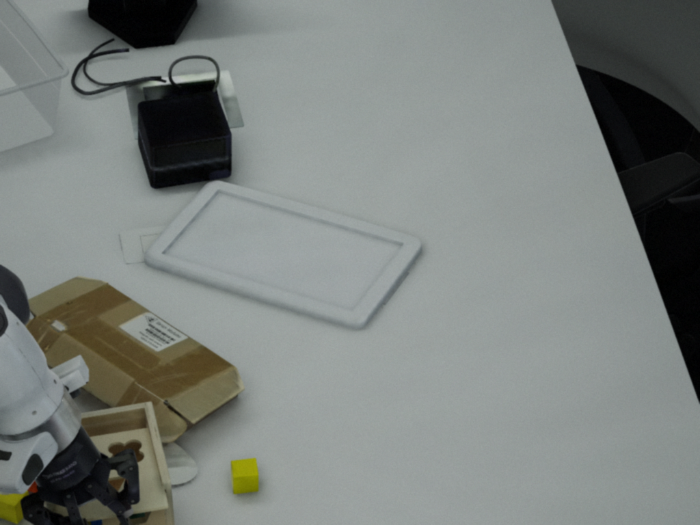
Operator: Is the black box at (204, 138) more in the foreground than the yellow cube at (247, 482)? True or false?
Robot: False
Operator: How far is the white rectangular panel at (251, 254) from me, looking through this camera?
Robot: 3.14 metres
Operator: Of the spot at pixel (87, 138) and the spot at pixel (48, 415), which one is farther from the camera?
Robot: The spot at pixel (87, 138)
